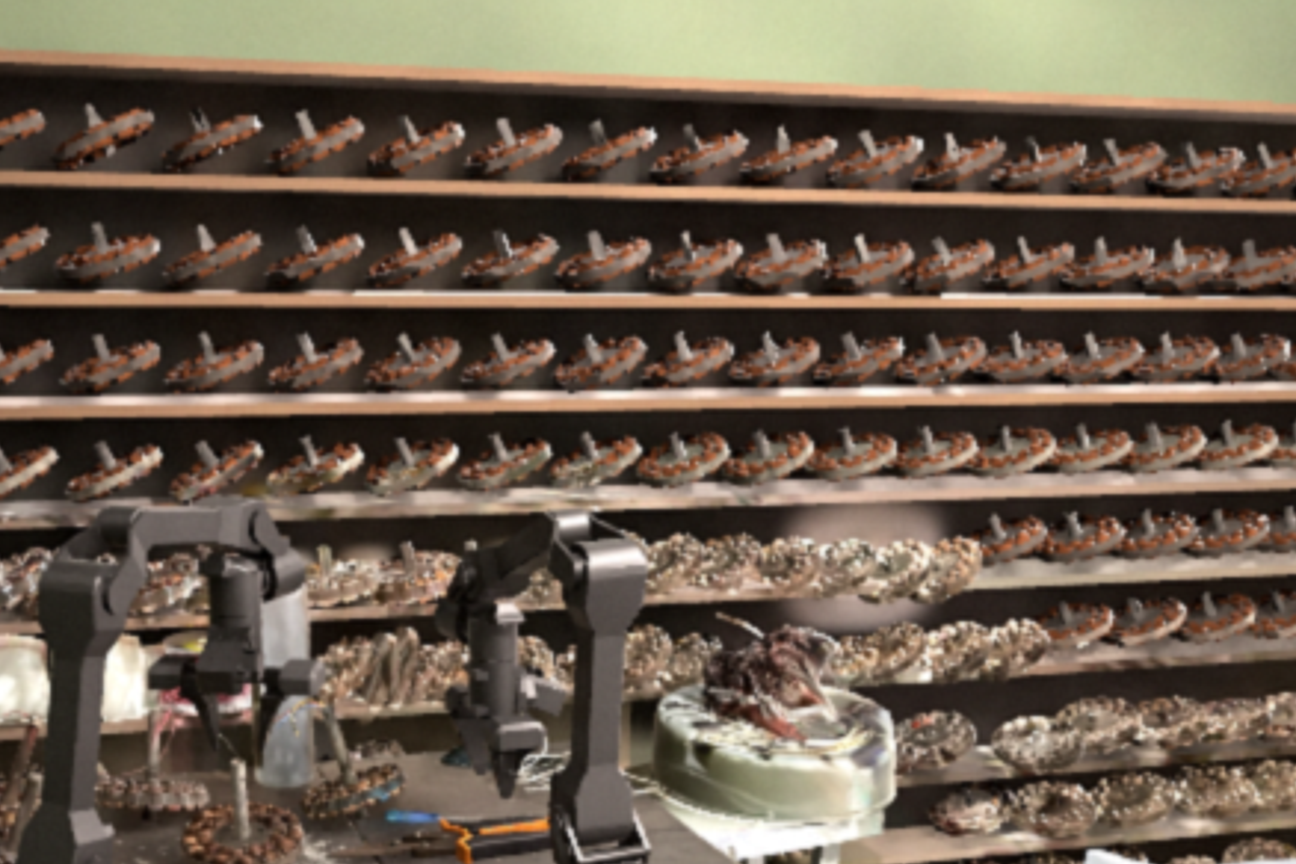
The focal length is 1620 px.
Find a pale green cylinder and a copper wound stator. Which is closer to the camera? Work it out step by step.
Pale green cylinder: pixel (717, 756), depth ~ 203.1 cm
Copper wound stator: pixel (205, 847), depth ~ 178.3 cm
Comparison: 178.3 < 203.1
Closer: copper wound stator
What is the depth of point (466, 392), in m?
2.31
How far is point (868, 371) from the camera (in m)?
2.31
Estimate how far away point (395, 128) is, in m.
2.21
